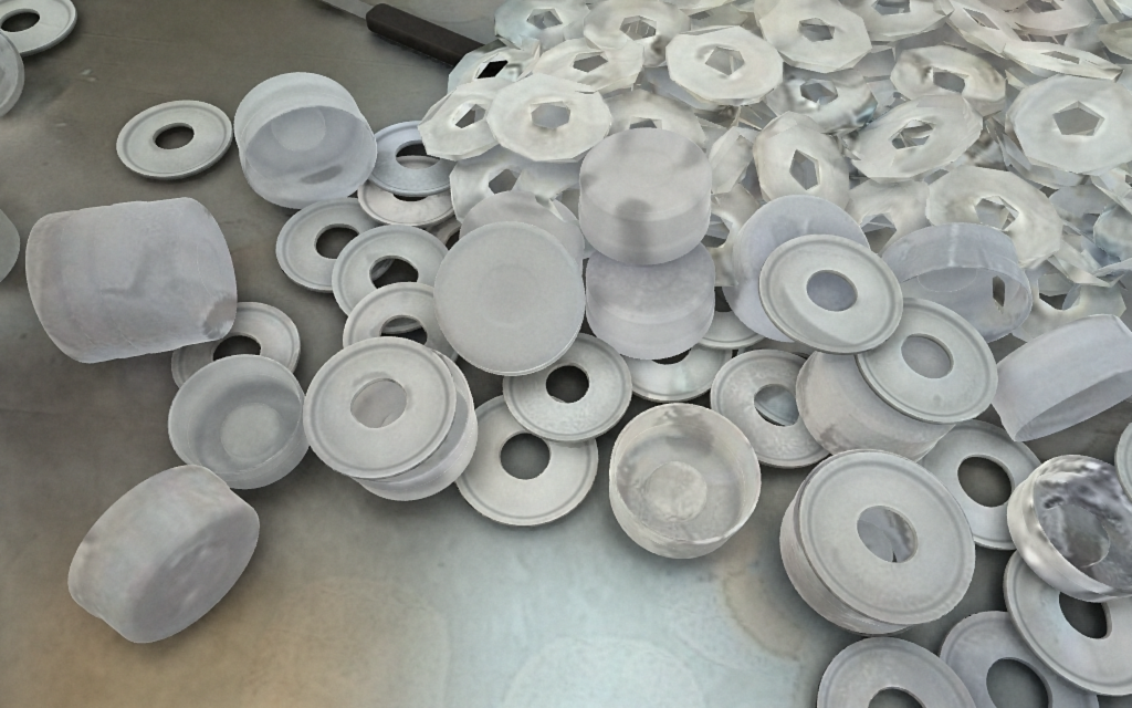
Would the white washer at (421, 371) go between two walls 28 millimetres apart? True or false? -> False
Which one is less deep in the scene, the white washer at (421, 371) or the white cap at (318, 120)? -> The white washer
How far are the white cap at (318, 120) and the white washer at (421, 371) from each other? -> 145 millimetres
